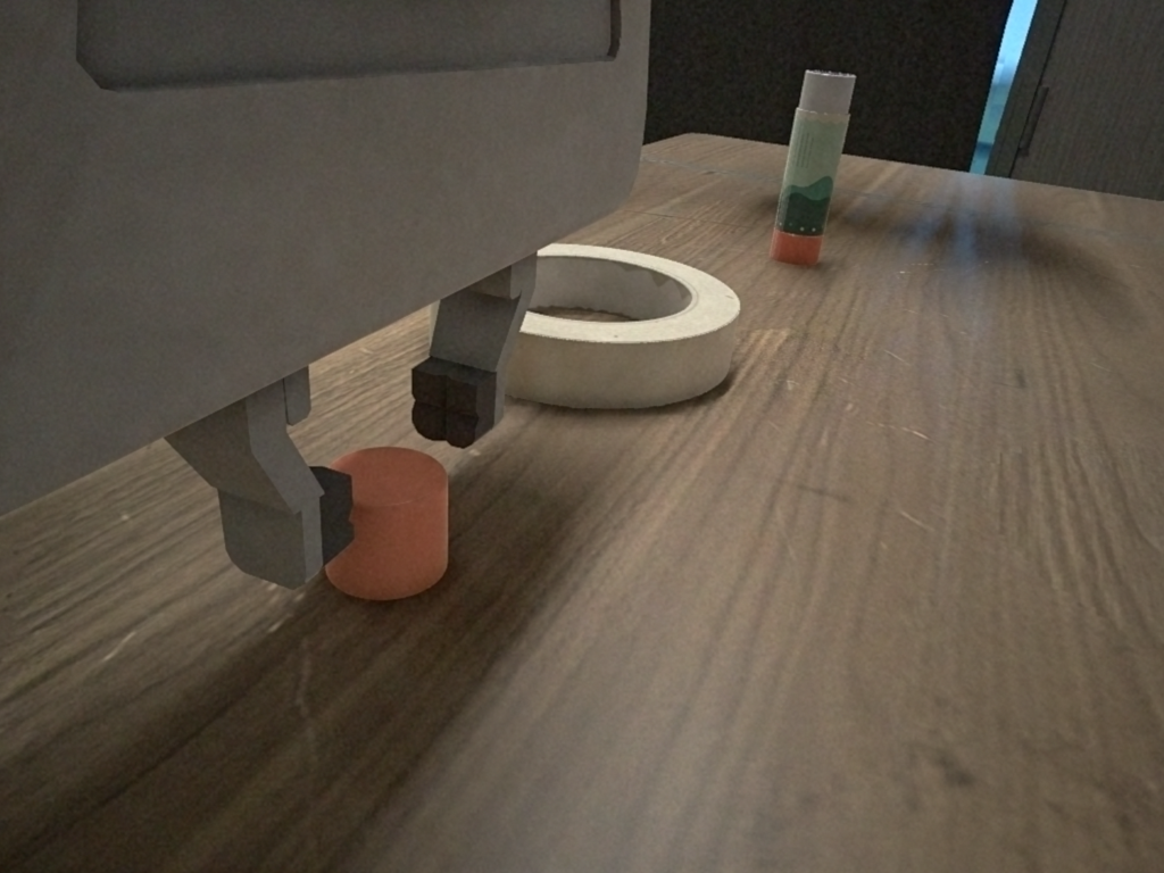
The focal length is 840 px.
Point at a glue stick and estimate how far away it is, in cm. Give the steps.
Pixel: (811, 190)
Endpoints: (792, 264), (831, 72)
Span in pixels = sqrt((831 - 792)^2 + (264 - 72)^2) = 196 px
True span: about 9.5 cm
Distance from the camera = focal length * true span / span in pixels = 840 * 9.5 / 196 = 40.7 cm
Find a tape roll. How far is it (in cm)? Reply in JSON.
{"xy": [555, 355], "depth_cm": 26.4}
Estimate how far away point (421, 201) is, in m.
0.134
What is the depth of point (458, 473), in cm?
22.9
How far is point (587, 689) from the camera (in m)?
0.162
